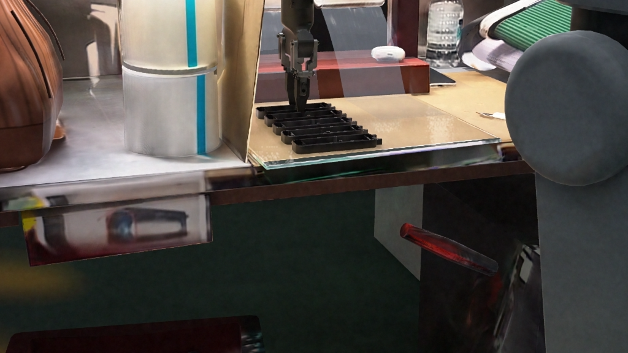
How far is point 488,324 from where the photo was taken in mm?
1593

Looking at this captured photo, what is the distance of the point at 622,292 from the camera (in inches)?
32.74

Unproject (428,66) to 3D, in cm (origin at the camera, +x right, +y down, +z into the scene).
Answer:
(19.4, -18.7, 151.1)

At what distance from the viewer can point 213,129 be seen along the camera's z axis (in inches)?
47.93

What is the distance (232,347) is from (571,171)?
0.936 m

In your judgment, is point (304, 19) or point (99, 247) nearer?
point (99, 247)

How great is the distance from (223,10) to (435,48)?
0.644 m

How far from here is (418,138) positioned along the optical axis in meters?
1.251

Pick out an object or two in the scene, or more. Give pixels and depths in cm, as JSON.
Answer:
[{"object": "white roll", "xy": [151, 100], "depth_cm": 116.9}, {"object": "clear sheet", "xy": [378, 97], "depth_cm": 147.0}]

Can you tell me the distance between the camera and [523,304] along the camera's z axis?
4.817ft

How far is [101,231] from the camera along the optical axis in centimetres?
113.6

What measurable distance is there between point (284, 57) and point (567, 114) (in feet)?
2.092

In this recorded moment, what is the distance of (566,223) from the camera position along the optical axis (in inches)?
34.20

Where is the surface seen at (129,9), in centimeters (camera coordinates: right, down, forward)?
(-24.0, -21.8, 115.7)

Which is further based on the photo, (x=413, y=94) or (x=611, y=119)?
(x=413, y=94)

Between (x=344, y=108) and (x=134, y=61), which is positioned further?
(x=344, y=108)

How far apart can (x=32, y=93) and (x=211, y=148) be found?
24.4 cm

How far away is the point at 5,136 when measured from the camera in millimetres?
1129
